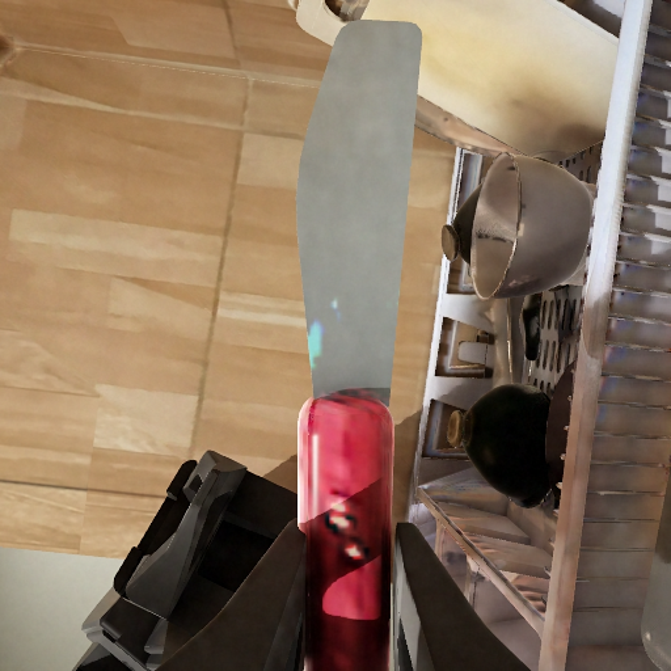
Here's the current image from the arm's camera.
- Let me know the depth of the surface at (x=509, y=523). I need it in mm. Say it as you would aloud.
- Six hundred fifty-seven millimetres
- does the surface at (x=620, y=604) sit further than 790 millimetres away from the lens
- No
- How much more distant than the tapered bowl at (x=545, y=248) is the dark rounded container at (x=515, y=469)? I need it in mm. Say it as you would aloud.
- One hundred thirty-three millimetres
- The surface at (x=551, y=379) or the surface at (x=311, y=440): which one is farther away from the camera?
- The surface at (x=551, y=379)
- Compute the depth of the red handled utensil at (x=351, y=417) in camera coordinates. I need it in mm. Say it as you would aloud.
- Ninety-four millimetres
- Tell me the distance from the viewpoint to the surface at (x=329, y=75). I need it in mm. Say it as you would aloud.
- Ninety millimetres
